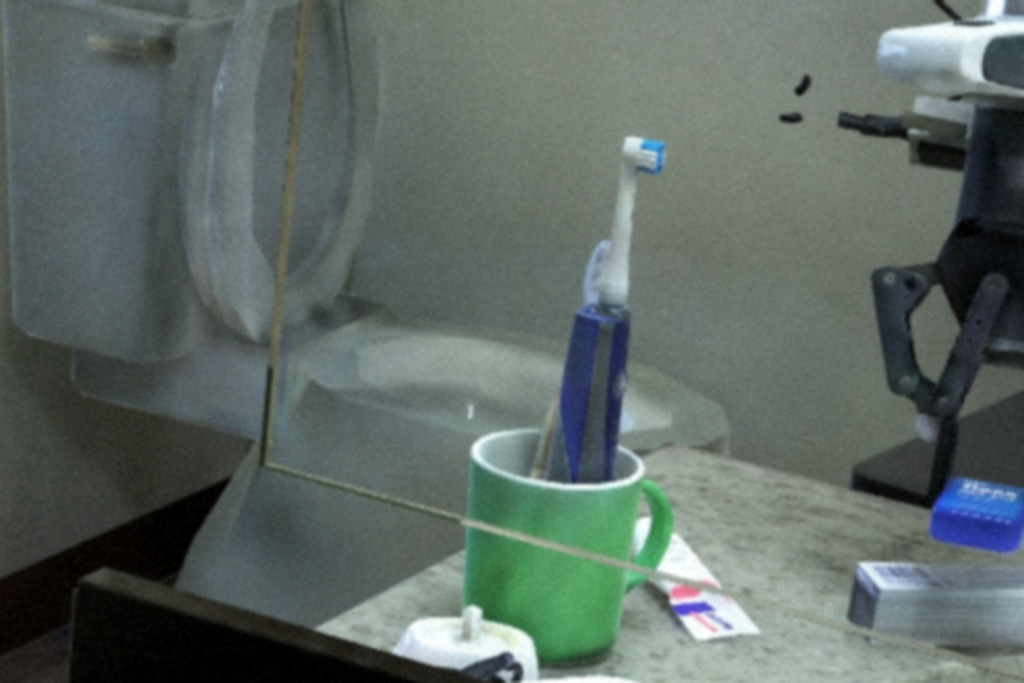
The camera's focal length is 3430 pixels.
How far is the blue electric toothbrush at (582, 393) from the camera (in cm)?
144.7
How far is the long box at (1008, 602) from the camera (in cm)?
169.3
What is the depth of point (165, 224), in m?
3.345
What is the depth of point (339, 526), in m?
3.436
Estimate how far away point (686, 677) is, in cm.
150.0
